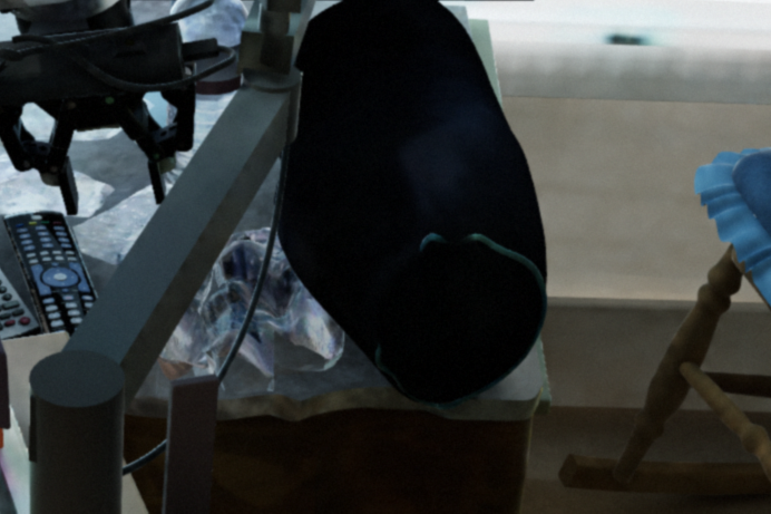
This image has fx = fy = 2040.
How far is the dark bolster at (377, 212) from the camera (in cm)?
145.2
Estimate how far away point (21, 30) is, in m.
1.31
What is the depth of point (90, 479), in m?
0.69
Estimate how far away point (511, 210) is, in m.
1.39
